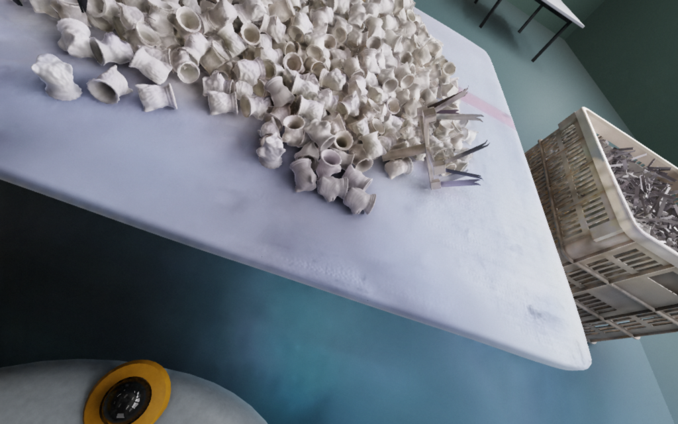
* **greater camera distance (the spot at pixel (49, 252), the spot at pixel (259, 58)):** the spot at pixel (49, 252)
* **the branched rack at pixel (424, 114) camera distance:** 0.30 m
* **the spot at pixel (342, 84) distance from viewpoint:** 0.35 m
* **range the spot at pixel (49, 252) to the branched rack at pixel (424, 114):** 0.72 m
